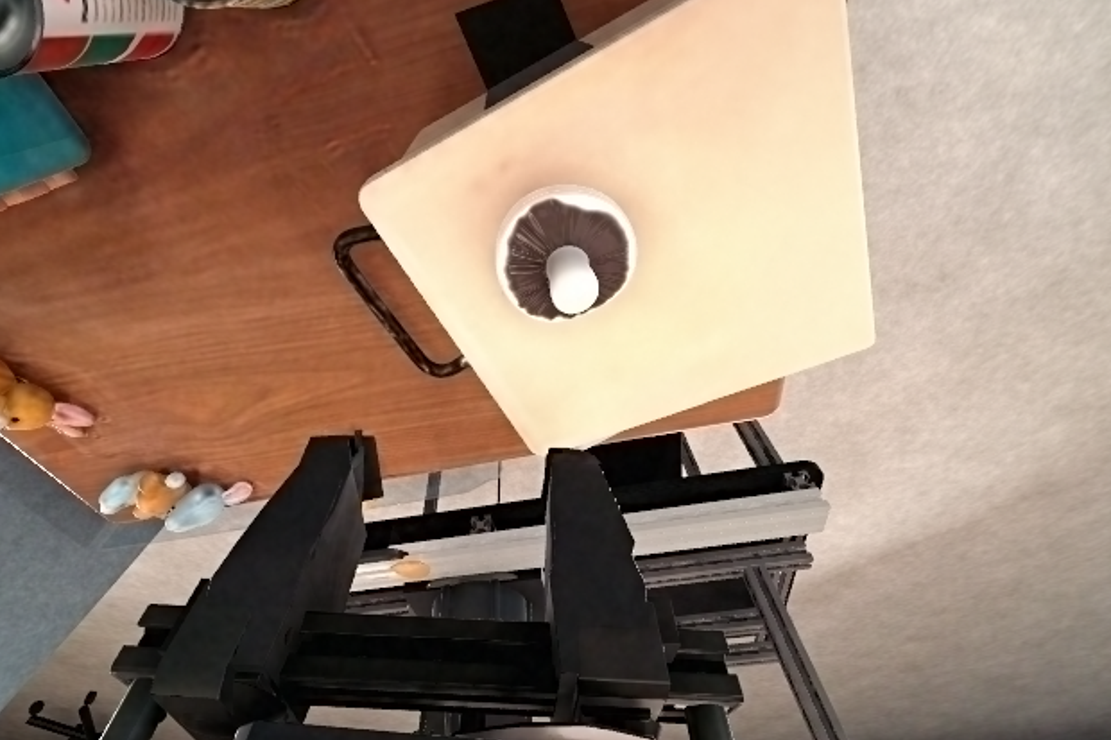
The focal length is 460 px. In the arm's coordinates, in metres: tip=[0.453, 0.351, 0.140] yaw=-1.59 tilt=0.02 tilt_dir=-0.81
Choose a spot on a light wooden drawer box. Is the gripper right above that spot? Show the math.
Light wooden drawer box: at (764, 269)
Going straight down, the gripper lands at: (474, 301)
Gap right in the picture ≈ 0.107 m
Gap up in the picture ≈ 0.012 m
Picture right, in the arm's axes = (cos(yaw), sin(yaw)) = (cos(-1.59), sin(-1.59)) = (-0.019, -1.000)
Picture up, in the arm's axes = (-sin(yaw), cos(yaw)) = (1.000, -0.019)
Move = gap right × picture right + gap up × picture up = 0.107 × (-0.019, -1.000) + 0.012 × (1.000, -0.019) = (0.010, -0.107) m
New position = tip + move = (0.453, 0.351) + (0.010, -0.107) = (0.463, 0.244) m
Length of the move = √(0.010² + (-0.107)²) = 0.107 m
Lined up (within 0.02 m)? 0.107 ≥ 0.02, so no
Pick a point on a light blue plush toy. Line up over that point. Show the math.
Light blue plush toy: at (169, 495)
Going straight down, the gripper lands at: (474, 301)
Gap right in the picture ≈ -0.260 m
Gap up in the picture ≈ -0.226 m
Picture right, in the arm's axes = (cos(yaw), sin(yaw)) = (cos(-1.59), sin(-1.59)) = (-0.019, -1.000)
Picture up, in the arm's axes = (-sin(yaw), cos(yaw)) = (1.000, -0.019)
Move = gap right × picture right + gap up × picture up = -0.260 × (-0.019, -1.000) + (-0.226) × (1.000, -0.019) = (-0.221, 0.264) m
New position = tip + move = (0.453, 0.351) + (-0.221, 0.264) = (0.232, 0.615) m
Length of the move = √((-0.221)² + 0.264²) = 0.344 m
Lined up already (within 0.02 m)? 0.344 ≥ 0.02, so no
